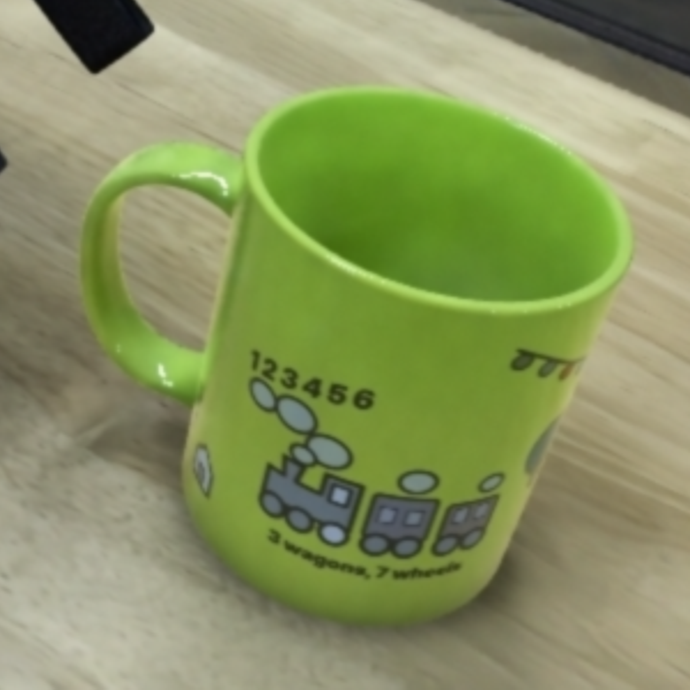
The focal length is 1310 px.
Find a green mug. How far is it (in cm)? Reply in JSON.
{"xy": [463, 261], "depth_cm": 33.4}
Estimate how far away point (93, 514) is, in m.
0.314
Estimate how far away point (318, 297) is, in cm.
25.8
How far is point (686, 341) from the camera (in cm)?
41.6
